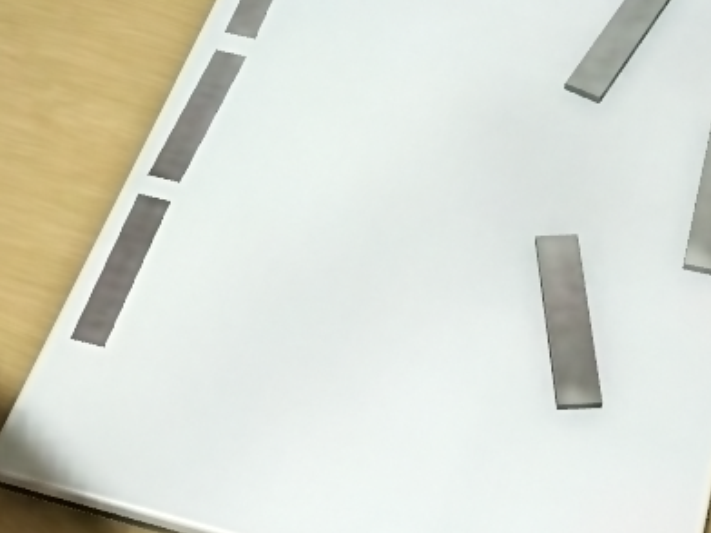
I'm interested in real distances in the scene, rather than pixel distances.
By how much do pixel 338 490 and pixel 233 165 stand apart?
0.403 ft

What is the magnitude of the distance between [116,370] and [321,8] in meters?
0.160

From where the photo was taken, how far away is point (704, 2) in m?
0.531

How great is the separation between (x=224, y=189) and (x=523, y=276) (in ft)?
0.327

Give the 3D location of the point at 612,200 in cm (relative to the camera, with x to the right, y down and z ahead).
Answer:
(8.1, -2.1, 48.0)

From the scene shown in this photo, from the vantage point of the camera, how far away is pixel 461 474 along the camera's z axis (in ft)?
1.387

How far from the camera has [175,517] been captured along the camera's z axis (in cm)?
41.5

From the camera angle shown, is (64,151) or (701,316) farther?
(64,151)

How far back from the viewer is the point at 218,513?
41.6cm

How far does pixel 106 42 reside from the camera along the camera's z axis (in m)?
0.540

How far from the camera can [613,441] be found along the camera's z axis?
428 mm

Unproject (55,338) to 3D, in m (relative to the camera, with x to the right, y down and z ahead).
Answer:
(-0.090, 0.021, 0.451)

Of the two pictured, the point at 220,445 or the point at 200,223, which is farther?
the point at 200,223

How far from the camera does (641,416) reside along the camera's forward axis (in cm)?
43.3

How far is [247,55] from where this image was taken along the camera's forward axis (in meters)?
0.518

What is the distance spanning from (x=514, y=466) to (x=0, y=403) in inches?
6.10
